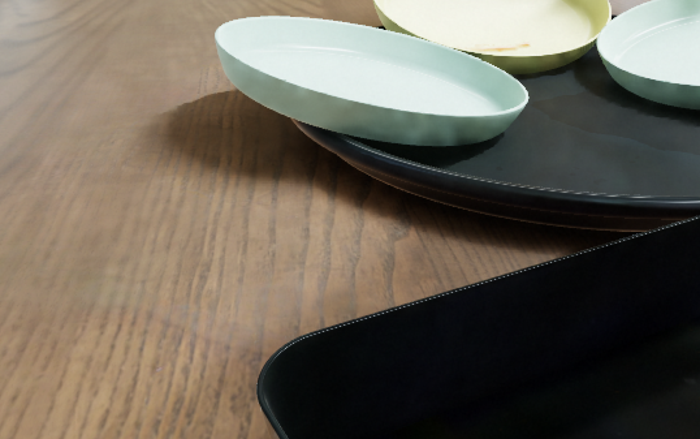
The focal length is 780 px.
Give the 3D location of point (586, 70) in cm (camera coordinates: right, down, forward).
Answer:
(17.0, -10.7, 56.1)

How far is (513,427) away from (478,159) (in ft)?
0.695

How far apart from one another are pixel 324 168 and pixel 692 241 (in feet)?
0.665

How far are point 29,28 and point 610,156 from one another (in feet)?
1.782

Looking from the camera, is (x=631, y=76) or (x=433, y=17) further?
(x=433, y=17)

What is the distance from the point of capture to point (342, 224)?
1.171 feet

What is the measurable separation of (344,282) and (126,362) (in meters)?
0.090

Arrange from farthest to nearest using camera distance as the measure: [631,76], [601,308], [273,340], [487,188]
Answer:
[631,76]
[487,188]
[273,340]
[601,308]

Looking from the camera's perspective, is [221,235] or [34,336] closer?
[34,336]

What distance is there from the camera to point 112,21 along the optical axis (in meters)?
0.735

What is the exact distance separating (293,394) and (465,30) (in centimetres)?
44.9

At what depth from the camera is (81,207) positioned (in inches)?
14.82

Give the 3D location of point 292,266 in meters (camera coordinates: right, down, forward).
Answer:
(-0.024, 0.019, 0.324)

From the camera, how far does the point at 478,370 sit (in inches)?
9.20

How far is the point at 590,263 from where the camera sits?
243mm

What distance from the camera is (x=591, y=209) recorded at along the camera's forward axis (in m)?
0.322

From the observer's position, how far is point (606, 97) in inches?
19.96

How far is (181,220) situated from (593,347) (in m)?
0.195

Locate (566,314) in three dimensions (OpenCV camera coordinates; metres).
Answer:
(0.068, 0.030, 0.244)

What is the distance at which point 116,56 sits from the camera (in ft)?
2.042

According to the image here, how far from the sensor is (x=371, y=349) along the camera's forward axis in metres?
0.214

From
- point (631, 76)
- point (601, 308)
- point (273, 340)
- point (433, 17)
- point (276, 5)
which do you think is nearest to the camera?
point (601, 308)

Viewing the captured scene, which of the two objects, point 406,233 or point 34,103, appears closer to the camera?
point 406,233
